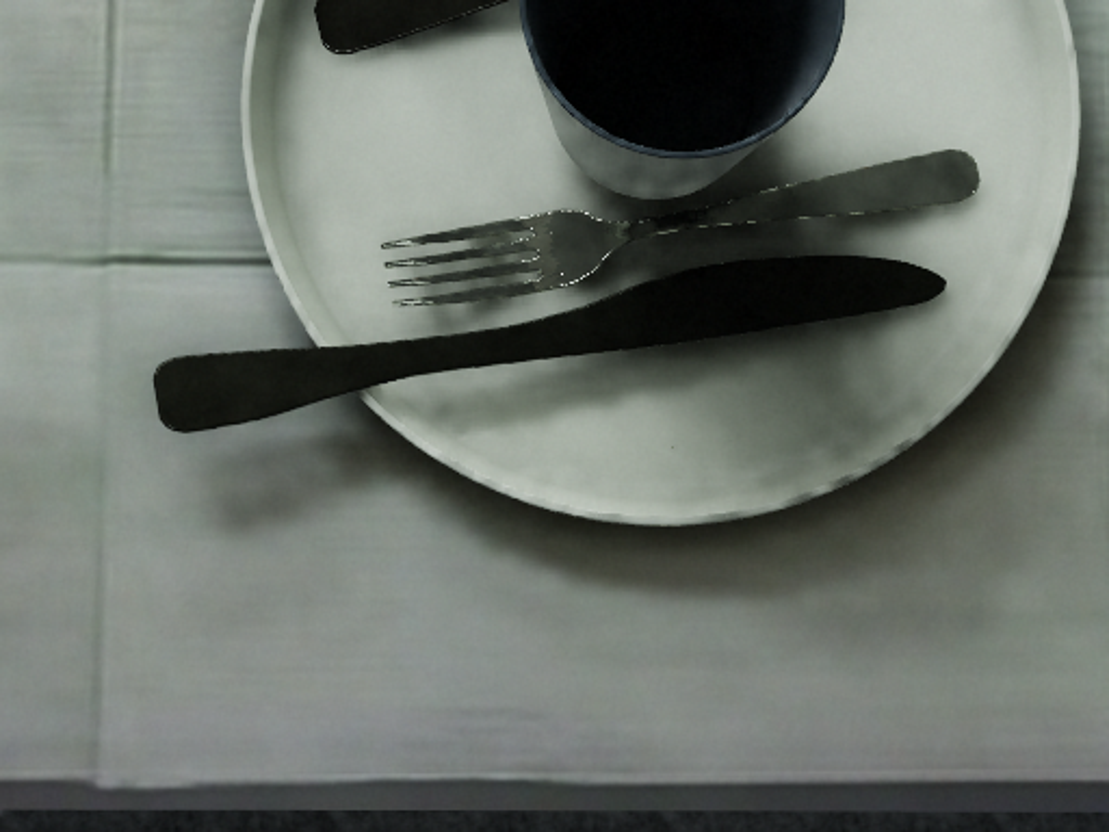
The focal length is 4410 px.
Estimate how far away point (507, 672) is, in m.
1.326
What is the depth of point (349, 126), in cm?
134.0
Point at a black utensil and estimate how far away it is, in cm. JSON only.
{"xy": [722, 297], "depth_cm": 132.8}
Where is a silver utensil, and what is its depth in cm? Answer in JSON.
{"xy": [854, 191], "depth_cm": 133.5}
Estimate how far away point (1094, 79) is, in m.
1.352
